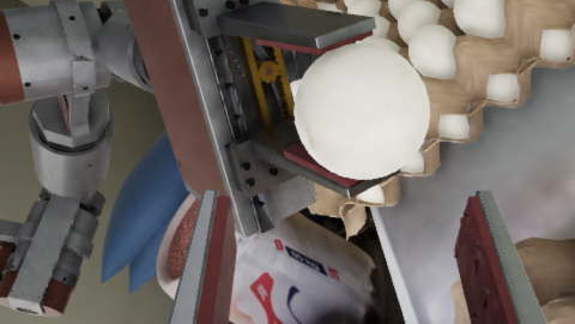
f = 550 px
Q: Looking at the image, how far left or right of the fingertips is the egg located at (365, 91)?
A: Right 0.006m
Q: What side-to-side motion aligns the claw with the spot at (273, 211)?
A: Left 0.026m
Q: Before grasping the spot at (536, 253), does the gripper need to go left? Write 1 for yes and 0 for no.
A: 0
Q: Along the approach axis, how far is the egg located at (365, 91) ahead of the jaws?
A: 0.028m
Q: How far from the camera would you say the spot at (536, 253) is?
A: 0.330m
